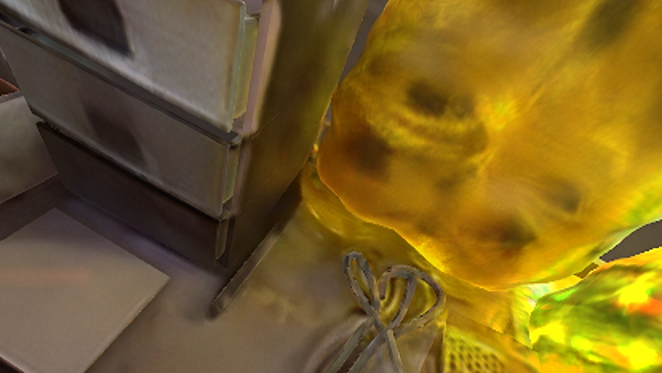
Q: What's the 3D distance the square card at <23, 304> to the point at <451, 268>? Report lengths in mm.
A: 284 mm.
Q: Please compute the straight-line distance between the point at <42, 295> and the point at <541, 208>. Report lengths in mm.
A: 293 mm.
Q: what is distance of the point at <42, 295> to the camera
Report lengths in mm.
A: 143 mm.
